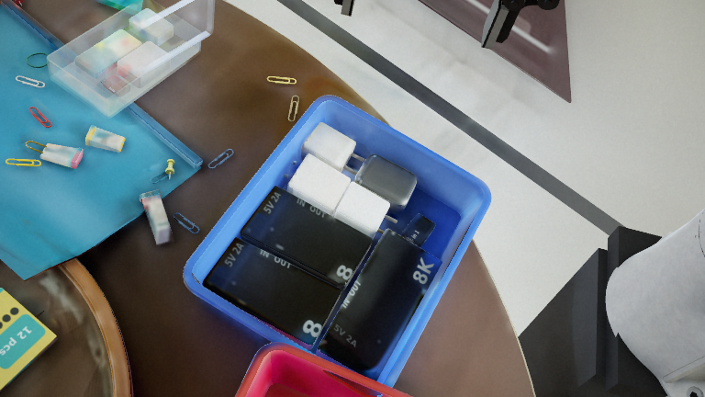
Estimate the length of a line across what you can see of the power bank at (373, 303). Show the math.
Real size: about 6.1 cm
Opposite edges: (350, 290), (408, 324)
Size in pixels = sqrt((408 - 350)^2 + (324 - 290)^2) = 67 px
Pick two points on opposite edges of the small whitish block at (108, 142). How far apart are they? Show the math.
Real size: about 3.5 cm
Opposite edges: (87, 134), (122, 147)
Size in pixels = sqrt((122 - 87)^2 + (147 - 134)^2) = 37 px
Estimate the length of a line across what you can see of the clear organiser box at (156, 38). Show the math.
Real size: about 17.3 cm
Opposite edges: (69, 92), (214, 3)
Size in pixels = sqrt((214 - 69)^2 + (92 - 3)^2) = 170 px
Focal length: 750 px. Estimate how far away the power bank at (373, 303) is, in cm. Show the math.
Depth = focal length * real size / size in pixels = 750 * 6.1 / 67 = 68.3 cm
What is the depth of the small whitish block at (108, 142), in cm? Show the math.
Depth = focal length * real size / size in pixels = 750 * 3.5 / 37 = 70.9 cm
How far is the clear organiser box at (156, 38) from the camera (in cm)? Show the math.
Depth = focal length * real size / size in pixels = 750 * 17.3 / 170 = 76.3 cm
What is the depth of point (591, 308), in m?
0.762
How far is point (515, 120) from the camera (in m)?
1.815
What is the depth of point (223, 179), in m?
0.759
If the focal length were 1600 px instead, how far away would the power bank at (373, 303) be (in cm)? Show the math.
Depth = focal length * real size / size in pixels = 1600 * 6.1 / 67 = 145.7 cm
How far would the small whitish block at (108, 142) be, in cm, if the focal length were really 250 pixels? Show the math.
Depth = focal length * real size / size in pixels = 250 * 3.5 / 37 = 23.6 cm
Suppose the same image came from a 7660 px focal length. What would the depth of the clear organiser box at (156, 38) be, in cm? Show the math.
Depth = focal length * real size / size in pixels = 7660 * 17.3 / 170 = 779.5 cm
